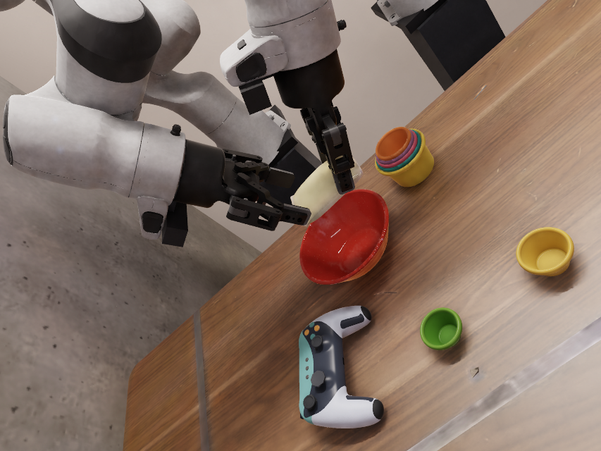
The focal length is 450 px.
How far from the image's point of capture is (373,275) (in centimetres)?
66.5

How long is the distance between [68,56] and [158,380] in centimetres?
65.8

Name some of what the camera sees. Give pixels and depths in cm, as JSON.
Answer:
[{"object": "orange stacking cup", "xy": [389, 150], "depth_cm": 71.6}, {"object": "green stacking cup", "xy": [441, 321], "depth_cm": 54.0}, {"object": "red bowl", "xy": [332, 258], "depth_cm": 72.9}, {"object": "small yellow stacking cup", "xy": [547, 250], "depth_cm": 50.7}]

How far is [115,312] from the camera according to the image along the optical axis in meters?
1.09

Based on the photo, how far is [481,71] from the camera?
0.74 meters

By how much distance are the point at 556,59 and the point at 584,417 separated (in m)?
0.49

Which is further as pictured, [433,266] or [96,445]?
[96,445]

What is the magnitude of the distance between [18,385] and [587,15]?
1088 millimetres

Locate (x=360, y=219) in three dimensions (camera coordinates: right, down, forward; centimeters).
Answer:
(9.6, -1.0, 72.8)

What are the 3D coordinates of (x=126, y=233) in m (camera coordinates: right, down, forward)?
(-0.518, 0.024, 1.348)

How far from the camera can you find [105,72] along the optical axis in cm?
45.9

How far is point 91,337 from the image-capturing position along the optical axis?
98.9 centimetres

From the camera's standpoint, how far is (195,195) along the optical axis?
1.706ft

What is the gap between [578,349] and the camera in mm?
436

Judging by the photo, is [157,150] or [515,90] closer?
[157,150]

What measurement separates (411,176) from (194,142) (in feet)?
1.10

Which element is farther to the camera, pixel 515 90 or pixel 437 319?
pixel 515 90

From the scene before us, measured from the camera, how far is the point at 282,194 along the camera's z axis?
1097 millimetres
